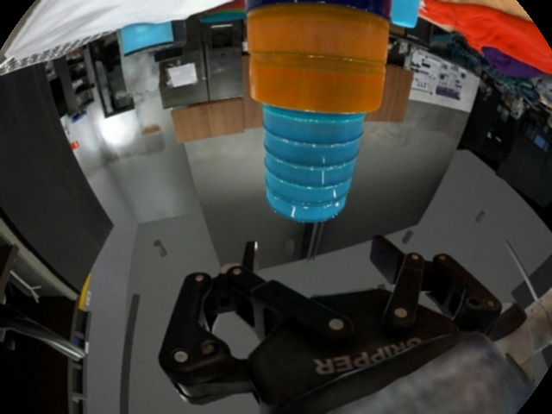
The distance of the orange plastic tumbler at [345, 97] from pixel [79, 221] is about 1.025 metres.
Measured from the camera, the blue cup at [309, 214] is 0.165 metres away.
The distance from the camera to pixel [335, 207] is 0.168 metres.
